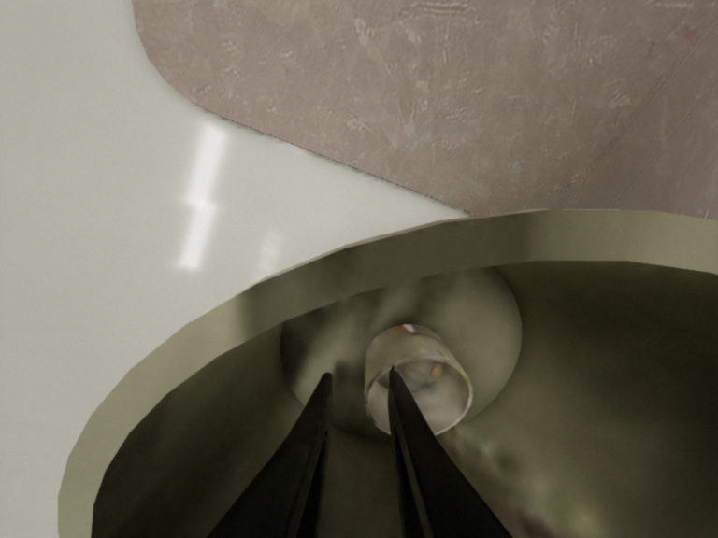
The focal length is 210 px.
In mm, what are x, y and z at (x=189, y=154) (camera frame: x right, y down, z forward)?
(-67, -45, 83)

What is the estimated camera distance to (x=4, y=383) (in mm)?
116

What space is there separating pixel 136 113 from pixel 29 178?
0.181ft

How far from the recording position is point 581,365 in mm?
80

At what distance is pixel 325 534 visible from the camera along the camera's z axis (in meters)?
0.088

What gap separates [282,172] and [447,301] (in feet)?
0.303

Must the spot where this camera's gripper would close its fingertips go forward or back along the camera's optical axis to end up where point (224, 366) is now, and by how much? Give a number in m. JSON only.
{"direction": "back", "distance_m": 0.039}

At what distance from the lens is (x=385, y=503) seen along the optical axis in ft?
0.339

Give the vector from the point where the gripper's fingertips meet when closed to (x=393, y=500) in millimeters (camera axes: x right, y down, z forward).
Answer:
(16, 65, 10)

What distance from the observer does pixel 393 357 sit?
84mm

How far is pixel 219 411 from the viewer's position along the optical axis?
0.066 metres

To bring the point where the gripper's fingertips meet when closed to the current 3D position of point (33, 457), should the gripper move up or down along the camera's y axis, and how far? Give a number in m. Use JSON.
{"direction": "down", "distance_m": 0.069}

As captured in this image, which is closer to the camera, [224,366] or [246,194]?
[224,366]

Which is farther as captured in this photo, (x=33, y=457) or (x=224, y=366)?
(x=33, y=457)

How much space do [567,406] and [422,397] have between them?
0.059 meters

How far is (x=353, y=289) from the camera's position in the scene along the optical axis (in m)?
0.022

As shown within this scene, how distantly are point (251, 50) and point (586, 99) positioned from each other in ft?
0.397

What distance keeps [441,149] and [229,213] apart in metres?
0.091

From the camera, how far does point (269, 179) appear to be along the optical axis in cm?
8.6

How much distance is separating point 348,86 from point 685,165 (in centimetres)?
13.7

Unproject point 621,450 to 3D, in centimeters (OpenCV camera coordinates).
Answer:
(8.9, 6.2, 7.2)

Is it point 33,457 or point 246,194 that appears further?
point 33,457

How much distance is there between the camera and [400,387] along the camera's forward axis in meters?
0.080

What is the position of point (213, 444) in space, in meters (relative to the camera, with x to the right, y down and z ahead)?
(-0.045, 0.055, 0.066)

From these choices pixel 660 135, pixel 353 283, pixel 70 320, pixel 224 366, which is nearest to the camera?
pixel 353 283

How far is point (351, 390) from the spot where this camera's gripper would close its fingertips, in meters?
0.027

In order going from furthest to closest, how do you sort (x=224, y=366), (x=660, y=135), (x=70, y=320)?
(x=70, y=320) → (x=660, y=135) → (x=224, y=366)
